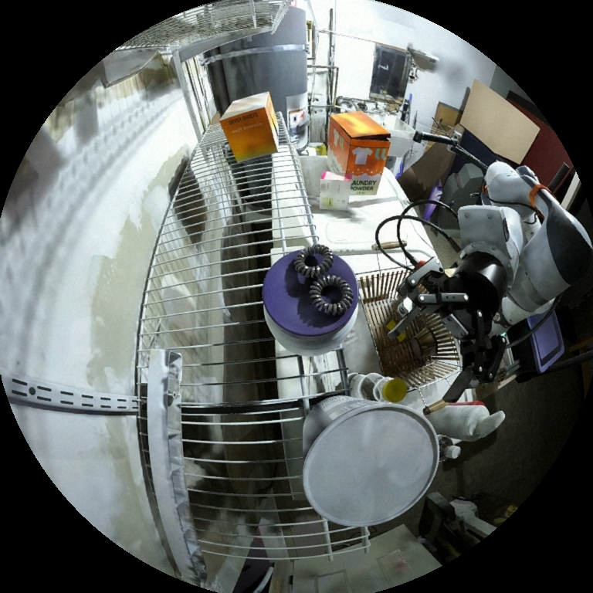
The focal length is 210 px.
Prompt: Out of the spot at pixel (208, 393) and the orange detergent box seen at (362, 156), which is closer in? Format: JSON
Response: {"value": "spot at pixel (208, 393)"}

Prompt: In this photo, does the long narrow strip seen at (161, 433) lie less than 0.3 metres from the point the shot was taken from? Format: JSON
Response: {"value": true}

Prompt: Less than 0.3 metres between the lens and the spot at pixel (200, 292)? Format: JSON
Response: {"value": false}

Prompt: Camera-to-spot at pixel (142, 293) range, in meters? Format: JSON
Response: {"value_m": 0.32}

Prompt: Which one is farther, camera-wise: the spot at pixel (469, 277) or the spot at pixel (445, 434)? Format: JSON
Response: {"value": "spot at pixel (445, 434)"}

